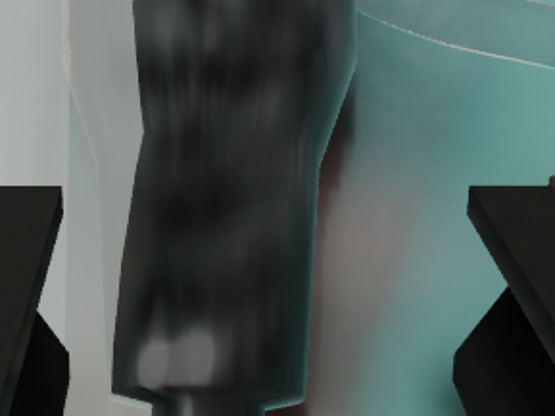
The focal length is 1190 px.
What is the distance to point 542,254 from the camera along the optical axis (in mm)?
95

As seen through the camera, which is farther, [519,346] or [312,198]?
[312,198]

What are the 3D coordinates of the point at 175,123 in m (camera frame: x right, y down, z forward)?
(-0.011, -0.009, 0.125)

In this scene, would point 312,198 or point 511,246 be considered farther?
point 312,198

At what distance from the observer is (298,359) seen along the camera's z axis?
0.413ft

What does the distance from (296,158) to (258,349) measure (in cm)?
2.2

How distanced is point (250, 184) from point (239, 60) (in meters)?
0.01

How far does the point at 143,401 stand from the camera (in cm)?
12.6

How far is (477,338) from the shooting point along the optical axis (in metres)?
0.11

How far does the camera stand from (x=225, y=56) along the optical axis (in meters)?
0.12

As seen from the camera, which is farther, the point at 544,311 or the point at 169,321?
the point at 169,321

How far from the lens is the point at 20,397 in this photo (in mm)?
98

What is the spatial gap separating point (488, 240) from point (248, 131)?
0.03m

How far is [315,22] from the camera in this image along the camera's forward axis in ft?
0.42

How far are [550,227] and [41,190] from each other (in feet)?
0.14

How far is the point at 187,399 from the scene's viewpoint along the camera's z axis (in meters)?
0.12

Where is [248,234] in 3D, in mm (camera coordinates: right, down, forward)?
(-3, 3, 123)
